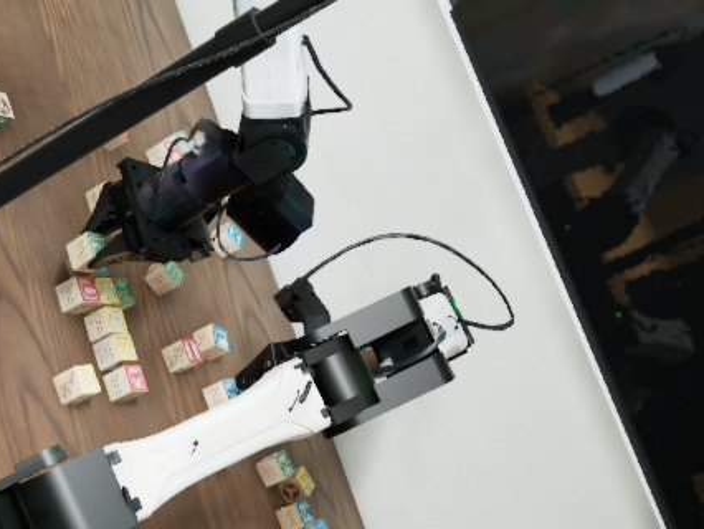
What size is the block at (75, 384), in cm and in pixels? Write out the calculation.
Actual span ≈ 4.2 cm
Edge pixels: (57, 394), (95, 375)
Apparent span = √((95 - 57)² + (394 - 375)²) = 42 px
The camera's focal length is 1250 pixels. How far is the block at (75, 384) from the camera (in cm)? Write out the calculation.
Distance = focal length × actual span / apparent span = 1250 × 4.2 / 42 = 125.0 cm
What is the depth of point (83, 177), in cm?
146.2
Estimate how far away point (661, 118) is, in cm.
153.7
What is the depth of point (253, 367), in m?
1.417
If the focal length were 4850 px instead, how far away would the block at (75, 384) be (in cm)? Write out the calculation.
Distance = focal length × actual span / apparent span = 4850 × 4.2 / 42 = 485.0 cm
